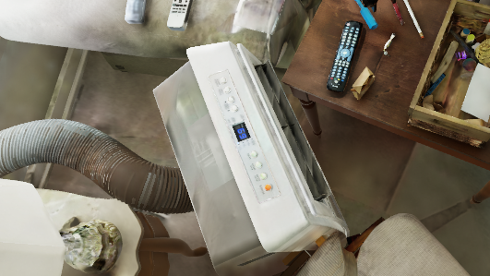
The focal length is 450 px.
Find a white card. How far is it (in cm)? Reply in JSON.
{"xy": [479, 102], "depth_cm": 109.1}
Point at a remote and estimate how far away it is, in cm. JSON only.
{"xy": [177, 21], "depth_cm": 117.3}
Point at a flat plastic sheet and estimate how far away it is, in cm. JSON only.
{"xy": [256, 4], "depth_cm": 117.5}
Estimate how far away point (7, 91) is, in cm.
176.0
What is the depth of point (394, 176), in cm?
167.7
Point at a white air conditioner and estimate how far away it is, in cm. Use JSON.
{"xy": [239, 186], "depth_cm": 91.1}
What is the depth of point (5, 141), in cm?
124.9
